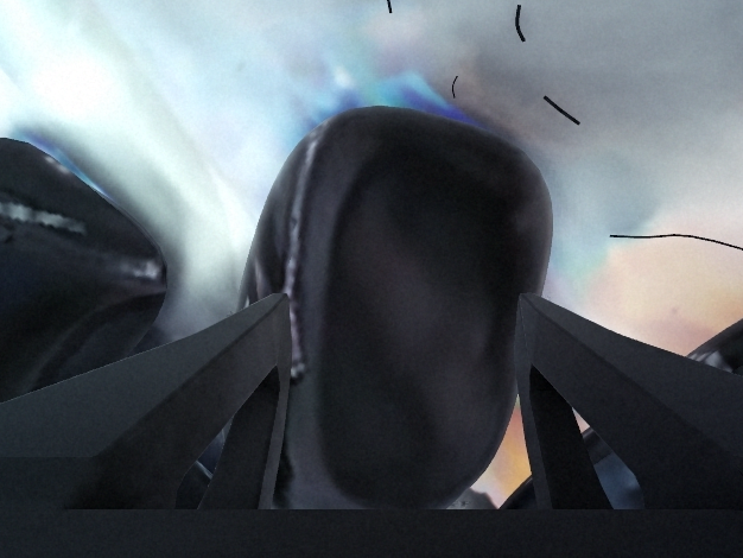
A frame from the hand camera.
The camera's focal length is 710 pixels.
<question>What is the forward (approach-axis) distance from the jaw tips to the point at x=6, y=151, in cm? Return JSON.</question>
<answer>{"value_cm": 7.2}</answer>
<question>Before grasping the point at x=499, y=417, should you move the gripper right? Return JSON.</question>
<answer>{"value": true}</answer>
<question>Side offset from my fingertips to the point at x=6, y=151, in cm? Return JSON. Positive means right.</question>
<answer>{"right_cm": -10.8}</answer>
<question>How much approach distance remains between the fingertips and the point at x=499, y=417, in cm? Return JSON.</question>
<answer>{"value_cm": 5.6}</answer>
